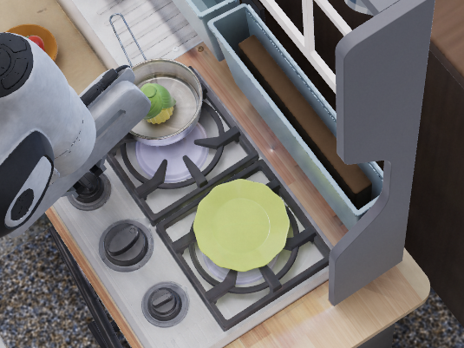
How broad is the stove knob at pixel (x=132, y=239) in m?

Looks like 0.05 meters.

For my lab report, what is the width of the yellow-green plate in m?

I'd say 0.10 meters.

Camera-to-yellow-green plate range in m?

It's 1.29 meters away.

